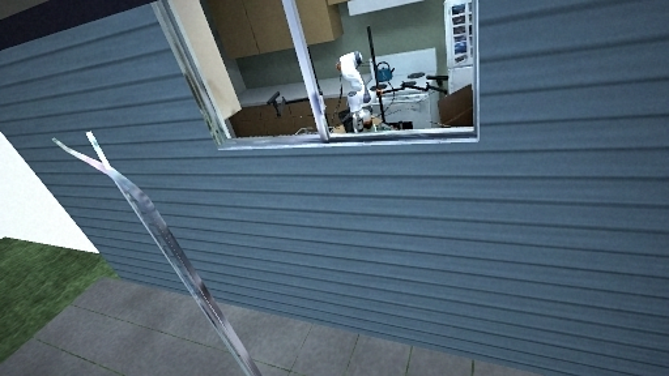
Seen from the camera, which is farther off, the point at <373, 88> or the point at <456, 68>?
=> point at <373, 88>
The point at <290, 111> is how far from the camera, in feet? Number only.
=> 13.8
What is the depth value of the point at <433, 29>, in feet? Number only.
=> 12.0
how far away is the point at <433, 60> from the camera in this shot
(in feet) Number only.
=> 12.2
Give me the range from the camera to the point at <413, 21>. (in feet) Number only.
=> 12.0
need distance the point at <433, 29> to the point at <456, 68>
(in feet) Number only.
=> 2.9
